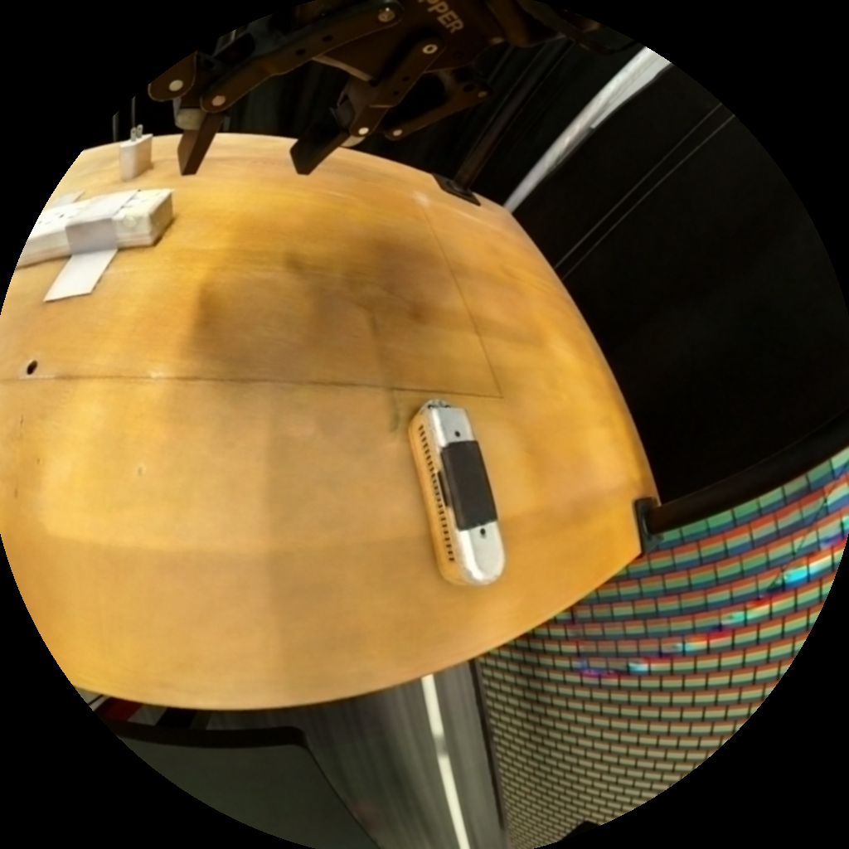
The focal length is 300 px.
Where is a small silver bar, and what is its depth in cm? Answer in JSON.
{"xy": [456, 474], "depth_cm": 12.2}
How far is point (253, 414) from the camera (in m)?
0.118
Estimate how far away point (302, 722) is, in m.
0.485
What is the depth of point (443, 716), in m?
0.641
